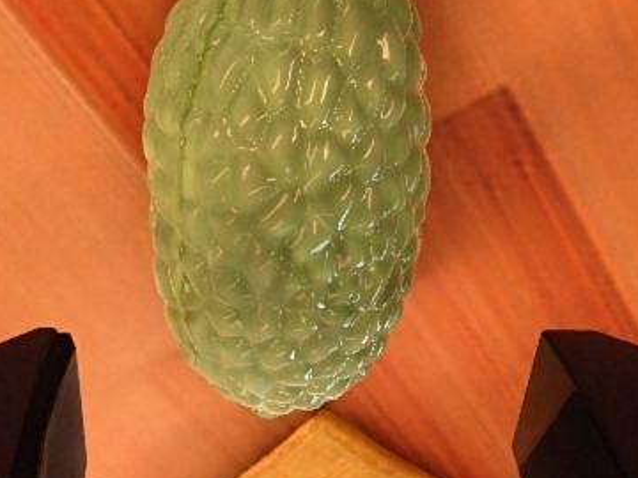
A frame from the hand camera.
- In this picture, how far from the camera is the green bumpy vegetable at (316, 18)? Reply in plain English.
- About 110mm.
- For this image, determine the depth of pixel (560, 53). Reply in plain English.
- Depth: 155mm.
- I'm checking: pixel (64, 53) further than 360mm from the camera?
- nope
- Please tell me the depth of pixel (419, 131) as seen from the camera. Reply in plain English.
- Maybe 126mm.
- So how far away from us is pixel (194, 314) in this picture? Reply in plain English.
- It's roughly 138mm from the lens.
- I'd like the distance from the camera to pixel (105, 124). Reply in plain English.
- Approximately 156mm.
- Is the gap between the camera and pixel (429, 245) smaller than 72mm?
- nope
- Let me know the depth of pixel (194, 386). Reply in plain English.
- It's roughly 195mm from the lens.
